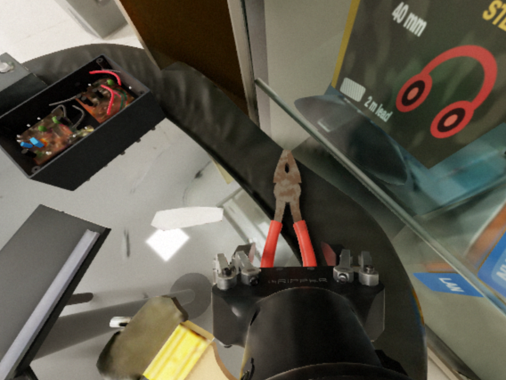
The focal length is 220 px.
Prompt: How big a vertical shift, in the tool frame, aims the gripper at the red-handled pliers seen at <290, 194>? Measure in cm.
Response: up 5.2

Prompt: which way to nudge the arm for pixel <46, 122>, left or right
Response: left

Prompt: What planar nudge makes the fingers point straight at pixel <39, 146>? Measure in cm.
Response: left 27.7 and up 10.5

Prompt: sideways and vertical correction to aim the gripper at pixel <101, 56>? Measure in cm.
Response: left 23.1 and up 22.1

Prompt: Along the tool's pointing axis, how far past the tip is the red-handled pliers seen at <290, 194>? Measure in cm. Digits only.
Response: 1.5

